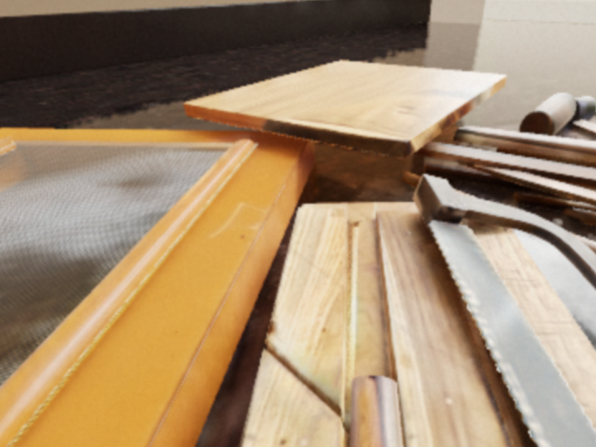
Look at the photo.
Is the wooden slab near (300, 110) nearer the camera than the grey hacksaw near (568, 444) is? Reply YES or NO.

NO

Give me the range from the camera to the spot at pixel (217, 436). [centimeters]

About 16.4 cm from the camera.

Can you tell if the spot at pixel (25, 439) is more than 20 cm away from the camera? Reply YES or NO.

NO

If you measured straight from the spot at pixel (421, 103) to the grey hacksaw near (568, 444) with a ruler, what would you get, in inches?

Approximately 15.4 in.

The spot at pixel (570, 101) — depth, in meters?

About 0.484 m.

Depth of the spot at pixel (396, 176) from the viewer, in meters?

Roughly 0.411 m.

